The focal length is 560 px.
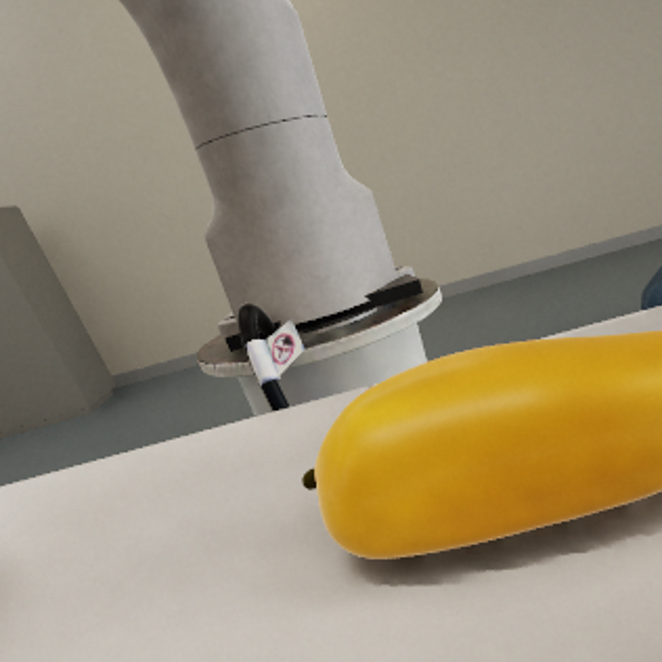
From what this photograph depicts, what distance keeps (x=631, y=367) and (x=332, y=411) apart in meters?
0.165

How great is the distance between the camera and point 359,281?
507mm

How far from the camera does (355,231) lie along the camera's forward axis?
1.697 feet

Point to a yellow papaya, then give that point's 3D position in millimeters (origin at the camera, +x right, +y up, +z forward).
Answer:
(537,403), at (50, -18, 126)

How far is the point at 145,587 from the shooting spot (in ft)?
0.565

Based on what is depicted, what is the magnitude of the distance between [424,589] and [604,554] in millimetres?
45

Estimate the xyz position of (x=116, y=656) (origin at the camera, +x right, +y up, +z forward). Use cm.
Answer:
(-5.4, -8.6, 14.3)

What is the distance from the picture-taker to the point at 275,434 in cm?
26.7

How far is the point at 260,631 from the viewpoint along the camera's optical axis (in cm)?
13.3

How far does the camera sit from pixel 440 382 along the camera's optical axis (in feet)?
0.467

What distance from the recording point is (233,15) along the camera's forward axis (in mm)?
475

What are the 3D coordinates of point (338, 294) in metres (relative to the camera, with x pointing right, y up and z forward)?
(0.015, 0.021, 0.498)

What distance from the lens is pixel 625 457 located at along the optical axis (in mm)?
116

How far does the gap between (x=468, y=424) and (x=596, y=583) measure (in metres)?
0.047
